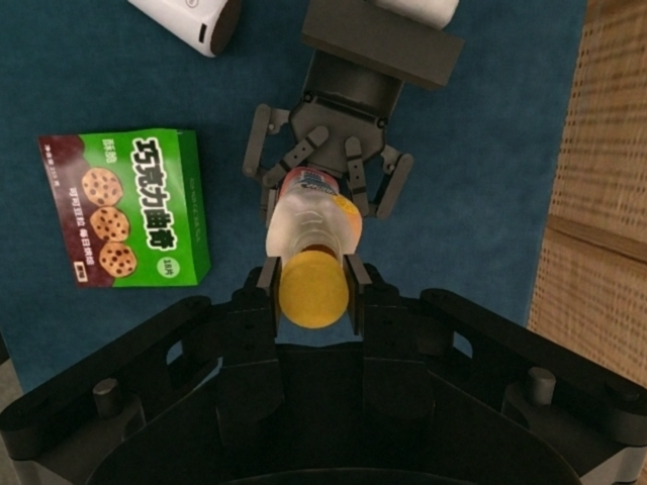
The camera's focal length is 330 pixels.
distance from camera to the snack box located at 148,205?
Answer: Around 0.320 meters.
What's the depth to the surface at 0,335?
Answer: The depth is 0.479 meters.
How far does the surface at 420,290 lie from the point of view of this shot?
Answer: Roughly 0.429 meters.
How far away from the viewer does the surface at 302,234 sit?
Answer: 0.189 meters from the camera.
